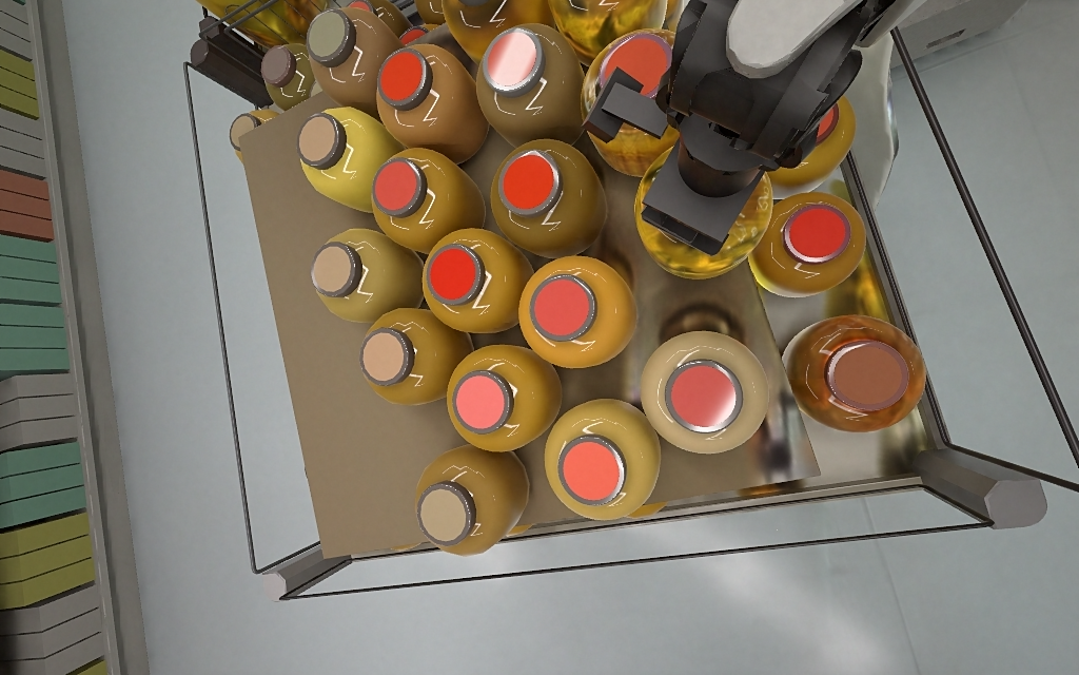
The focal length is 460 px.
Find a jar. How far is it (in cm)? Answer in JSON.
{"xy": [517, 381], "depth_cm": 49.4}
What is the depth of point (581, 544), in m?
1.426
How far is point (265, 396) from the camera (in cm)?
184.7
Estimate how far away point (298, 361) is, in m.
0.735
